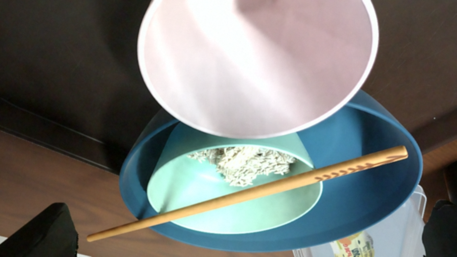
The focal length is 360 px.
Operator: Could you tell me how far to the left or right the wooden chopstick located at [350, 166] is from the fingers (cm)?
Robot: From here, 6.5 centimeters right.
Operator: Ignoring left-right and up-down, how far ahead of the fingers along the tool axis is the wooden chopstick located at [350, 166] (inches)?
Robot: 3.9 inches forward.
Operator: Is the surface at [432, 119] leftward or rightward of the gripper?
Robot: right
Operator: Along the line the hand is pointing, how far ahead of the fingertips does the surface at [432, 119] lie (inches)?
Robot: It's 6.4 inches.
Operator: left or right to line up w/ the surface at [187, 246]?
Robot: My answer: left.
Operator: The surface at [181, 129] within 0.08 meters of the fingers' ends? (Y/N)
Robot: N
